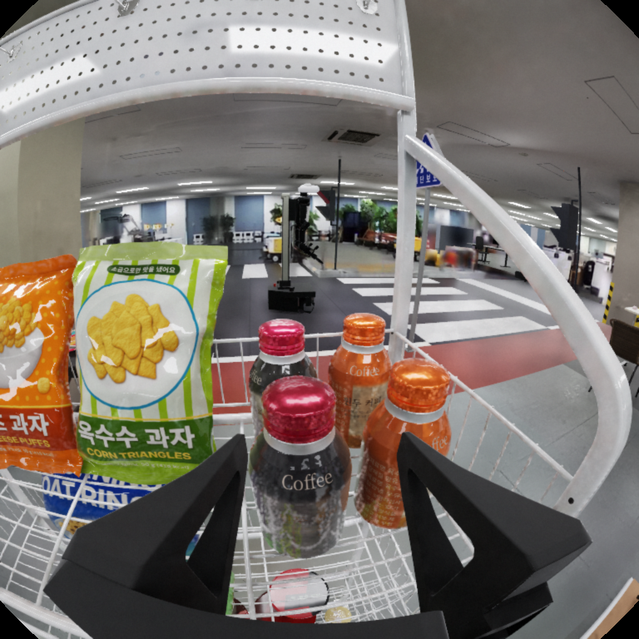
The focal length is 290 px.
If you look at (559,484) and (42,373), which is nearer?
(42,373)

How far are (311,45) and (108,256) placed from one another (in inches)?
11.66

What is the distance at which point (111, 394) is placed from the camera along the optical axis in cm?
19.0

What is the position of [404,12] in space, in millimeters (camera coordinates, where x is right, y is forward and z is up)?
(100, 196, 358)

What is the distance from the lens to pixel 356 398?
0.250 meters

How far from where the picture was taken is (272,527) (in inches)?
5.74

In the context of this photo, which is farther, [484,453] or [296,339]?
[484,453]

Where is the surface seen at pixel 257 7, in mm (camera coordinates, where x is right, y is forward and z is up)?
(-65, 176, 325)

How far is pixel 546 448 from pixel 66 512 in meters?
2.076

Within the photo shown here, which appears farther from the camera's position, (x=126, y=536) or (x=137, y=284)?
(x=137, y=284)

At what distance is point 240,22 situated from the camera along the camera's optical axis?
0.590 feet

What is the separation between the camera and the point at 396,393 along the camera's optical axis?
16.2 centimetres

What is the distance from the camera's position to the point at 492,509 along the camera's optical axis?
0.155ft

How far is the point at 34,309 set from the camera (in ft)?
0.634

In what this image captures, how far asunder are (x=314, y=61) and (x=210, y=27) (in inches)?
4.64

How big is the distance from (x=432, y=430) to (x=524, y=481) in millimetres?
1569

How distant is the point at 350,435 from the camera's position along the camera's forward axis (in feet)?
0.867
